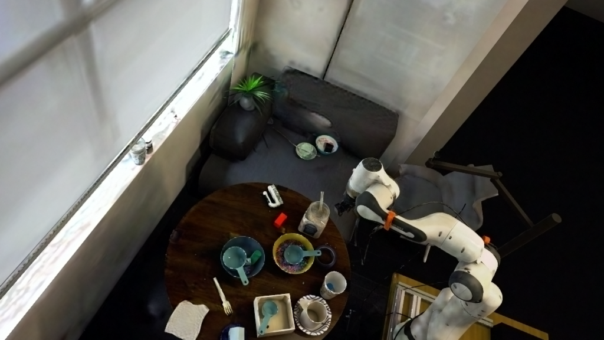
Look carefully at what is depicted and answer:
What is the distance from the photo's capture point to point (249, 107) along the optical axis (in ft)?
8.770

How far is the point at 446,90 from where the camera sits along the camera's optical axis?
2670 mm

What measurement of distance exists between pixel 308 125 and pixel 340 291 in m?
1.680

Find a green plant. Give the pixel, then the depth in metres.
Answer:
[246,102], 2.611 metres

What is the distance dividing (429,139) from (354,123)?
2.195 ft

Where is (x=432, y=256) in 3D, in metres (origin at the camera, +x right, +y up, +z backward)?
(1.042, -0.692, -3.120)

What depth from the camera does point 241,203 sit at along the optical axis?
174.1 cm

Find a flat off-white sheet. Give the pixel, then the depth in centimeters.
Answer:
[190,322], 140.8 centimeters

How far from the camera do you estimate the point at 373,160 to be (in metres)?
1.365

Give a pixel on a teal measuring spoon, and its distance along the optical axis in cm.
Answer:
(271, 307), 150.1 cm

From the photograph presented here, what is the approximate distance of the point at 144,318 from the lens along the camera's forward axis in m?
2.358

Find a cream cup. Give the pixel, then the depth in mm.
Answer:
(319, 312), 1513 mm

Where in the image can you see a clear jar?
(309, 220)

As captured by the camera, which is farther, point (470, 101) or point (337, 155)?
point (337, 155)

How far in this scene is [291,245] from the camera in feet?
5.300

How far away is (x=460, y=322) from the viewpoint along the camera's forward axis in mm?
1375

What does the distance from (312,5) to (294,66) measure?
520mm

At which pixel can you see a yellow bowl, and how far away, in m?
(302, 239), 1.647 m

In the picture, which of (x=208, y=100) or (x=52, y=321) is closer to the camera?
(x=52, y=321)

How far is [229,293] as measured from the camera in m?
1.503

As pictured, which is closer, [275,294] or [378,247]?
[275,294]

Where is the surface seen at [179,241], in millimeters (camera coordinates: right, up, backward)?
(-497, -289, -1573)

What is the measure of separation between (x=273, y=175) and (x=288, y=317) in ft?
4.476
